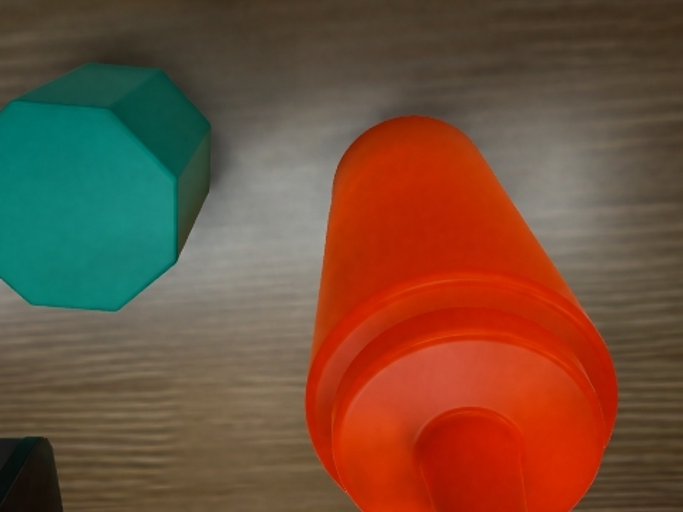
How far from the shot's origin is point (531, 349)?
6.7 centimetres

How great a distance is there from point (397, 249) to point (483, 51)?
0.267 feet

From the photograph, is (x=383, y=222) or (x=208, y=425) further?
(x=208, y=425)

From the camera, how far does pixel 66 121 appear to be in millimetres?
108

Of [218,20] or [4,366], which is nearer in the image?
[218,20]

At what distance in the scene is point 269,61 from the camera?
14.5 centimetres

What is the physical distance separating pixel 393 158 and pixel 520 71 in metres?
0.047

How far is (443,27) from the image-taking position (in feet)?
0.471

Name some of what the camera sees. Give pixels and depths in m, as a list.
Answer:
- green block [70, 194]: 0.113 m
- red squeeze bottle [505, 360]: 0.067 m

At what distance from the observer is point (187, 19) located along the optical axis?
14.1 cm

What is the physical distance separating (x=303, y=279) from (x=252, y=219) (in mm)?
20

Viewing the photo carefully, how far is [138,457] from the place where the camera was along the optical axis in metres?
0.187

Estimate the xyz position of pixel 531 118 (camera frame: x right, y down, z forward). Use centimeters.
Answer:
(4.2, -3.0, 15.2)

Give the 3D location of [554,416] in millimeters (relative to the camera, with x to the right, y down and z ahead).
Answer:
(21, 16, 69)

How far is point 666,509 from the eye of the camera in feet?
0.656

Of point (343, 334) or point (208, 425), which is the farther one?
point (208, 425)

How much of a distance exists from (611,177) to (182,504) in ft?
0.472

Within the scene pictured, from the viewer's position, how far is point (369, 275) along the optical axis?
0.078m
